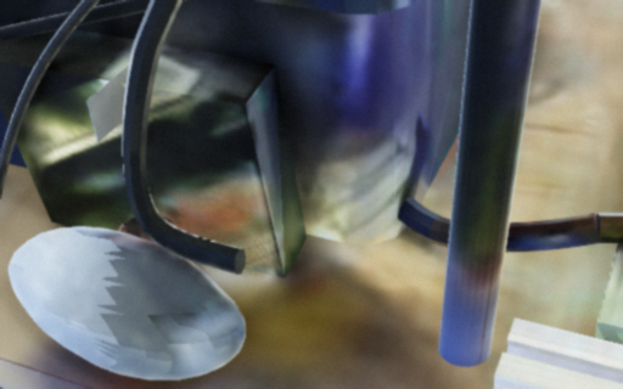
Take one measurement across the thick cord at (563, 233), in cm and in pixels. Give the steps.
Physical size ~ 1.5 cm
Endpoints: (562, 218), (565, 247)
Size in pixels = sqrt((565 - 562)**2 + (247 - 218)**2) = 29 px
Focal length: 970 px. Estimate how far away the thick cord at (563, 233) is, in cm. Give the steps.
Distance from the camera = focal length * physical size / size in pixels = 970 * 1.5 / 29 = 50.2 cm
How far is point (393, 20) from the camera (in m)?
0.462
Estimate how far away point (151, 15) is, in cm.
40.4
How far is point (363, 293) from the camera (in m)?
0.544
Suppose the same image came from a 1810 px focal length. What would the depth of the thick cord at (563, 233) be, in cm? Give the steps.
Distance from the camera = focal length * physical size / size in pixels = 1810 * 1.5 / 29 = 93.6 cm
